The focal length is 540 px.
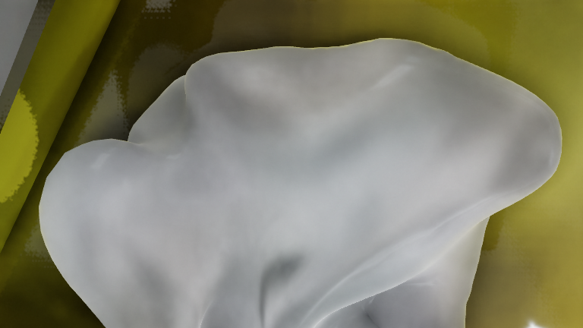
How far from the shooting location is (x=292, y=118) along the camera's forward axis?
79 mm

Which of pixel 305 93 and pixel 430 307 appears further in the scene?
pixel 430 307

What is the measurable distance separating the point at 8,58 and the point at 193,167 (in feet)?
0.166

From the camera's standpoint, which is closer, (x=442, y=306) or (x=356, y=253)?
(x=356, y=253)

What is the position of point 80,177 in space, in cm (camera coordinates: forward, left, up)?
(7.9, 3.1, -0.2)

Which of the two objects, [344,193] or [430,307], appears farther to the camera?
[430,307]

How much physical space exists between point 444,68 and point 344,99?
0.015m

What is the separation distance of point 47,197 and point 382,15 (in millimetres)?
62

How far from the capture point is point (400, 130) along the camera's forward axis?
0.078 m

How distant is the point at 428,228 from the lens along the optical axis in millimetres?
84

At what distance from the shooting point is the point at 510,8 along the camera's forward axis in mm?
92

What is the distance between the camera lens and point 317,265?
0.283 feet

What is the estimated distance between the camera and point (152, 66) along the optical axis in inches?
3.86

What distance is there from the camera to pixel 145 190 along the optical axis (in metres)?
0.085

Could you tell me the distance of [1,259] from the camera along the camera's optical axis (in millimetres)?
122

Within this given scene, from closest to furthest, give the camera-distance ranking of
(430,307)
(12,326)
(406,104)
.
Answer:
(406,104)
(430,307)
(12,326)

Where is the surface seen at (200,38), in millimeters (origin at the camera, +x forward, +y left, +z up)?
(95, 16, 22)

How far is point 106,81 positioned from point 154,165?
0.025 m

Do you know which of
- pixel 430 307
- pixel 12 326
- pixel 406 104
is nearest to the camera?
pixel 406 104

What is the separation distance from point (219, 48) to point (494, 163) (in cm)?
5.0

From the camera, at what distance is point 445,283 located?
10.8cm

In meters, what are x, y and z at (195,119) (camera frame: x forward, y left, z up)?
(0.083, 0.015, 0.007)

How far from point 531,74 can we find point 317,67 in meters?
0.044
